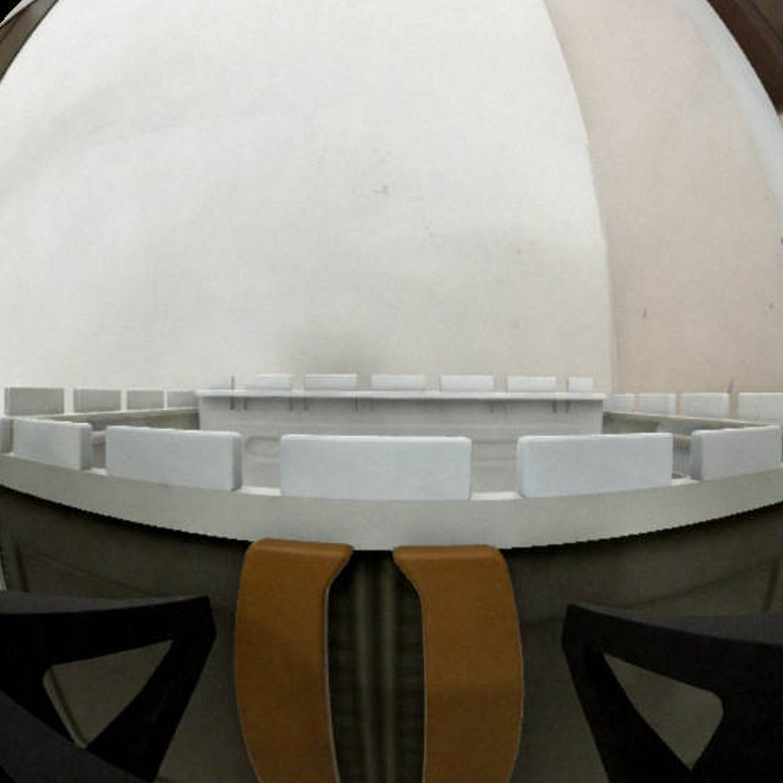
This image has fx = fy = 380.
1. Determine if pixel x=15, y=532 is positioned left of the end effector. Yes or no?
Yes
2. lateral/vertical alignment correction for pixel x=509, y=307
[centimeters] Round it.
Right 14 centimetres; up 18 centimetres
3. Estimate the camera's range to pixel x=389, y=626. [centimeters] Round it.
About 10 centimetres
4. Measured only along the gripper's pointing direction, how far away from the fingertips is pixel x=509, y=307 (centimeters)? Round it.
About 38 centimetres
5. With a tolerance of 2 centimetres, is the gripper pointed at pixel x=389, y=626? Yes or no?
Yes
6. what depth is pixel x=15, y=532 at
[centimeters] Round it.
About 10 centimetres
